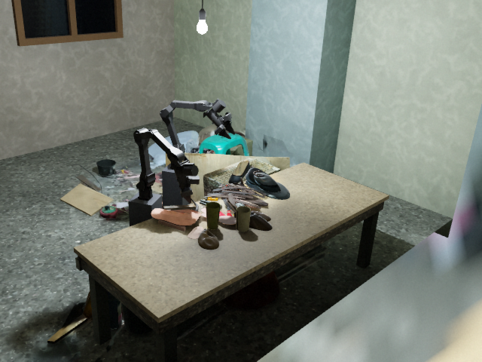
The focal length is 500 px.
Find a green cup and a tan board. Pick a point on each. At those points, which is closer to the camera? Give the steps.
Green cup: pixel (213, 218), depth: about 249.9 cm
Tan board: pixel (83, 195), depth: about 402.0 cm
Comparison: 249.9 < 402.0
Answer: green cup
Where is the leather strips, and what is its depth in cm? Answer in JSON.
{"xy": [254, 203], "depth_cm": 279.3}
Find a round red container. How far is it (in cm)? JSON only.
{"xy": [107, 209], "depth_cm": 372.3}
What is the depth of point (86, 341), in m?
2.537
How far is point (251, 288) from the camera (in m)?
2.775
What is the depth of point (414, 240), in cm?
349.3
